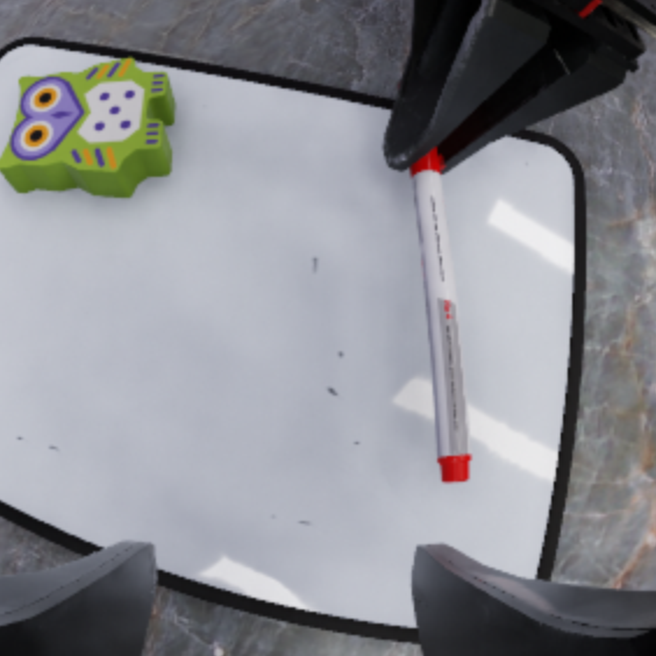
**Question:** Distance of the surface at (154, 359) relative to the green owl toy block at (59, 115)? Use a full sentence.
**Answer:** The direct distance between the green owl toy block at (59, 115) and the surface at (154, 359) works out to 10.6 centimeters.

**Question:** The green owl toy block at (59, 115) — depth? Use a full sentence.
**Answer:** Relative to the camera, the green owl toy block at (59, 115) sits at a depth of 19.2 centimeters.

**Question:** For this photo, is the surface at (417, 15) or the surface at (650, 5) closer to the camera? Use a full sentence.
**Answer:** Out of the surface at (417, 15) and the surface at (650, 5), closest to the camera is the surface at (650, 5).

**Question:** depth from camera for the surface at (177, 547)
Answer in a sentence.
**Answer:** The distance between the camera and the surface at (177, 547) comes out to 17.7 centimeters.

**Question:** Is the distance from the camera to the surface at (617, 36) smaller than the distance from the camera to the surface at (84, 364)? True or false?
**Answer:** true

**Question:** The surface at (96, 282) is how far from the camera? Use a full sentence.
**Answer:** Along the camera's viewing axis, the surface at (96, 282) is 19.9 centimeters out.

